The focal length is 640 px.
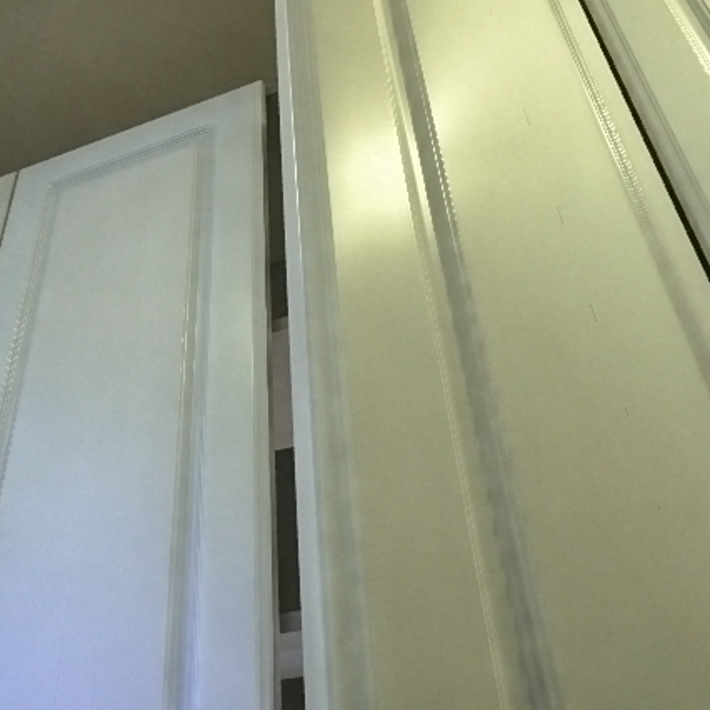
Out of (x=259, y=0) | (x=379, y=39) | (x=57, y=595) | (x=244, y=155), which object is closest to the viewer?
(x=379, y=39)

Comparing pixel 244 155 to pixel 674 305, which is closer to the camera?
pixel 674 305

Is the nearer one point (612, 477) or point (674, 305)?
point (612, 477)

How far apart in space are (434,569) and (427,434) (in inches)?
2.05

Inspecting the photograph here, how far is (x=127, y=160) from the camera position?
854 mm

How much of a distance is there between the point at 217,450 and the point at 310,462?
1.230 feet

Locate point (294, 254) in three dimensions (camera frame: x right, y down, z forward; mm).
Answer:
(-25, -40, 265)

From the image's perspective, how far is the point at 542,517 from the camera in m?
0.251

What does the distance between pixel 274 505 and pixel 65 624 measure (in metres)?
0.203

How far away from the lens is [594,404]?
0.318 m

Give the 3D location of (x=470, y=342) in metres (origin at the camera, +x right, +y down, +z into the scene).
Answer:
(0.052, -0.005, 0.290)

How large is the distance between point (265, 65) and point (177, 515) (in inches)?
28.49

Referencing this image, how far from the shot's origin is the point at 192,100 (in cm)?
102.6

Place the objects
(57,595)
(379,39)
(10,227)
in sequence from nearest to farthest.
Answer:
(379,39)
(57,595)
(10,227)

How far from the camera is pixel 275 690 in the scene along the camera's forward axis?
1.464ft

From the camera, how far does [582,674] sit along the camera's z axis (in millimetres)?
219

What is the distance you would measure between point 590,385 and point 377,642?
19.5 cm

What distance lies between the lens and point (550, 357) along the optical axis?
1.042 ft

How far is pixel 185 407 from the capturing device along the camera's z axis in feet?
1.988

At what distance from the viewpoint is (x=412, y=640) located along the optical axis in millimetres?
187

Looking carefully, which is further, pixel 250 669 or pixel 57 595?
pixel 57 595

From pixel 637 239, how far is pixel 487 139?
142 mm

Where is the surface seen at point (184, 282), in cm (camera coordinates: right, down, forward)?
(-18.4, -7.6, 69.3)
